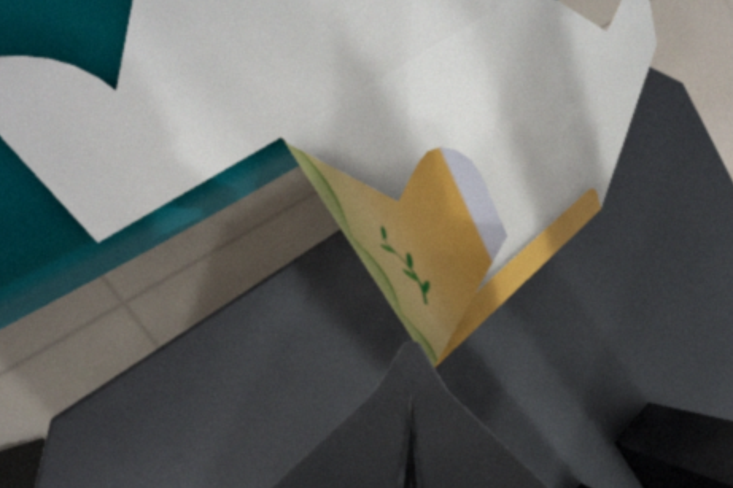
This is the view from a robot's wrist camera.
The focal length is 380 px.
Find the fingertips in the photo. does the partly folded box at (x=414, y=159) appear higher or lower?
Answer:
Higher.
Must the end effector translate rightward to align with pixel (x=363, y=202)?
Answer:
No.
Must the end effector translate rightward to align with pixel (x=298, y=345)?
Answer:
No.
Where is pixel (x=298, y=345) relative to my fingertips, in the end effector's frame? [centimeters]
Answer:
7.0 cm to the left / 7.3 cm down / 9.5 cm forward.
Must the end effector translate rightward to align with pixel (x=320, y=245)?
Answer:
No.
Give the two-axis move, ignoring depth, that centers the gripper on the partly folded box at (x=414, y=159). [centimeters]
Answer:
0.1 cm to the right / 4.1 cm up.
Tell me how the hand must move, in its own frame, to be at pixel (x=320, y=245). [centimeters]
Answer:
5.8 cm to the left / 2.5 cm down / 13.5 cm forward.
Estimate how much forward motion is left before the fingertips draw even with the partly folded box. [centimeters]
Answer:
7.7 cm.
